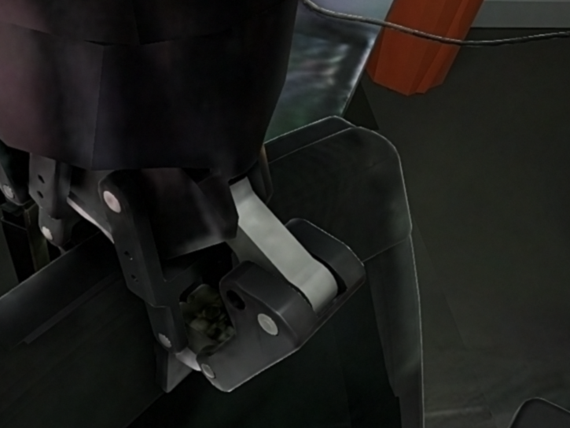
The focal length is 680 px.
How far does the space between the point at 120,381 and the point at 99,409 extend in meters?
0.011

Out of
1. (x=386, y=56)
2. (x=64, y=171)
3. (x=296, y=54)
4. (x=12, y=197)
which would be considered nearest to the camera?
(x=64, y=171)

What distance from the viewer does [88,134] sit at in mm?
121

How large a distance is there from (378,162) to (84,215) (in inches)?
5.12

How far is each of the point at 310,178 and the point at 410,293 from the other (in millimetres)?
103

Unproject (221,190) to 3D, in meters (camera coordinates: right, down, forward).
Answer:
(-0.014, -0.005, 0.145)

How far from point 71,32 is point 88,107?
0.015 m

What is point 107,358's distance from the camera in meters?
0.213

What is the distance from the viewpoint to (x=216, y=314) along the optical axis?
20.4cm

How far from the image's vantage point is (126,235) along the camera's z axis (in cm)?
16.6

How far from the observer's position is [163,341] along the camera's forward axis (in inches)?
7.84

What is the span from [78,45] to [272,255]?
6.6cm

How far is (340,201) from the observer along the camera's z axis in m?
0.269

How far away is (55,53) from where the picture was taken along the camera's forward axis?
10.9 centimetres

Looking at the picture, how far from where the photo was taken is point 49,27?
105 mm

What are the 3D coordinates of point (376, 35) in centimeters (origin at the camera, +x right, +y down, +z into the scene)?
(7.6, -14.9, 57.0)

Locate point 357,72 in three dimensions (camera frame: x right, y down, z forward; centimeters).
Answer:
(5.7, -11.1, 53.5)

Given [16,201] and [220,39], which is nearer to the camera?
[220,39]

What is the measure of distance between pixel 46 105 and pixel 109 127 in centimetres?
1.2

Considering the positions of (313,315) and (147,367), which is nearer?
(313,315)

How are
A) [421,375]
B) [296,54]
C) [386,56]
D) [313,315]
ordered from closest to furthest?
[313,315]
[421,375]
[296,54]
[386,56]

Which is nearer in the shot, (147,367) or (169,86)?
(169,86)

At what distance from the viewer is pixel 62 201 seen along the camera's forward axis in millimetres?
190
